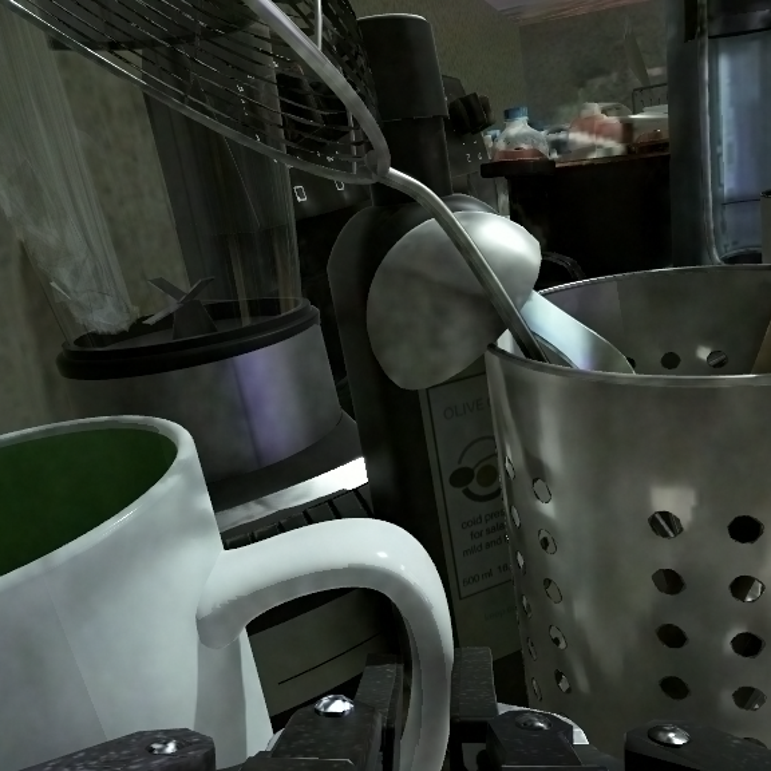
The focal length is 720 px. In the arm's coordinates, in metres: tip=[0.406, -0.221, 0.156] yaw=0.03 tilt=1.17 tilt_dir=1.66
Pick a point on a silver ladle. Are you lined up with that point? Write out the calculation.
Silver ladle: at (433, 321)
Going straight down, the gripper lands: below the image
Offset right in the image ≈ 0.009 m
Offset up in the image ≈ 0.067 m
Image right, in the arm's axes = (cos(yaw), sin(yaw)) = (cos(0.03), sin(0.03)) = (1.000, 0.030)
Image up, in the arm's axes = (-sin(yaw), cos(yaw)) = (-0.030, 1.000)
Move = offset right * image right + offset up * image up = 0.009 * (1.000, 0.030) + 0.067 * (-0.030, 1.000) = (0.007, 0.067) m
Target = tip + move = (0.406, -0.221) + (0.007, 0.067) = (0.413, -0.154) m
Distance to move = sqrt(0.007^2 + 0.067^2) = 0.067 m
Lined up (within 0.02 m)? 0.067 >= 0.02, so no
